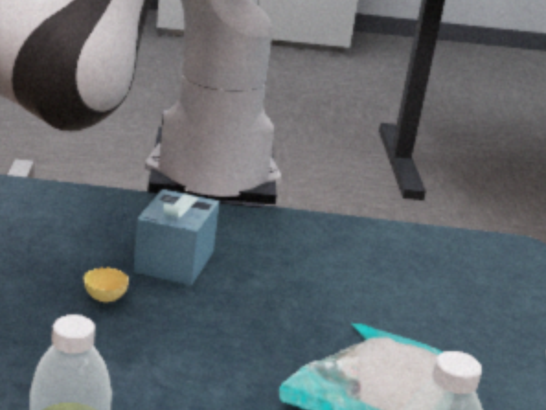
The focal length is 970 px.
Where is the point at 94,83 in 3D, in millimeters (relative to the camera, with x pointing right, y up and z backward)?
(-134, 91, -729)

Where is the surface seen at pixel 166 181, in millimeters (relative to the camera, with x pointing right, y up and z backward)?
(-141, 32, -1284)

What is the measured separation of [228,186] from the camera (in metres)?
1.276

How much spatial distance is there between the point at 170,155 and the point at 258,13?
8.63 inches

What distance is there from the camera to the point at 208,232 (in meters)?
1.107

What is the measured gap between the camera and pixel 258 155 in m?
1.293

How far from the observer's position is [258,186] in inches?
51.40

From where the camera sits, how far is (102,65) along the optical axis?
729 millimetres

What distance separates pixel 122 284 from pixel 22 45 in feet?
1.238

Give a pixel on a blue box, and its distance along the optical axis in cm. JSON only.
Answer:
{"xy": [171, 254], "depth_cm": 107.0}

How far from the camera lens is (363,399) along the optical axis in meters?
0.878

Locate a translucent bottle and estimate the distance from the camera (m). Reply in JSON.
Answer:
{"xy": [81, 407], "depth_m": 0.700}

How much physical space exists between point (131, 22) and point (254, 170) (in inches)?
21.91

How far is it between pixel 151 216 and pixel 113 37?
363 millimetres

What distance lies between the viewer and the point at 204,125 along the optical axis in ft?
4.101

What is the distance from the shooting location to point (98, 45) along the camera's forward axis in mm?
725
